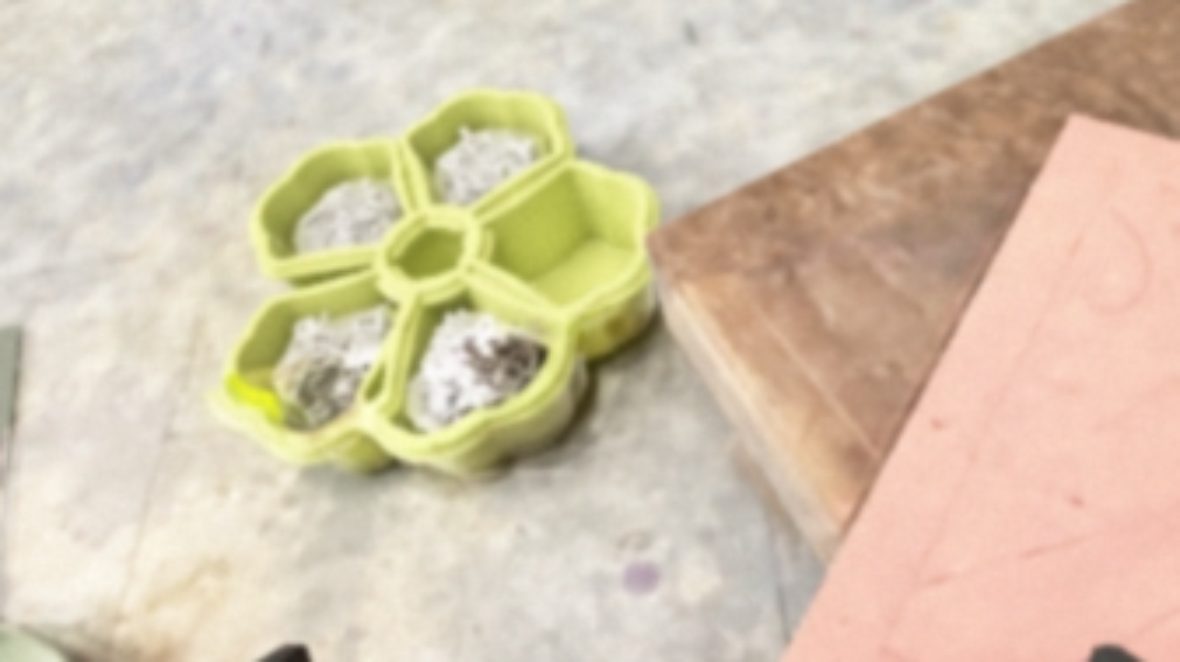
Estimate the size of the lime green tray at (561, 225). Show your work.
Real size ≈ 20.5 cm
Edge pixels: (259, 265), (654, 295)
Apparent size = √((654 - 259)² + (295 - 265)²) = 396 px
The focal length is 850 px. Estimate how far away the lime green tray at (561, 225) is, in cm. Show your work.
Depth = focal length · real size / apparent size = 850 · 20.5 / 396 = 44.0 cm
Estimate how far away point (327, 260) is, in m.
0.438
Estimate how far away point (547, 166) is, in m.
0.450
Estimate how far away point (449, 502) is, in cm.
41.8
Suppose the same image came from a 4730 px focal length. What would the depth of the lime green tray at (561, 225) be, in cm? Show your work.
Depth = focal length · real size / apparent size = 4730 · 20.5 / 396 = 244.9 cm
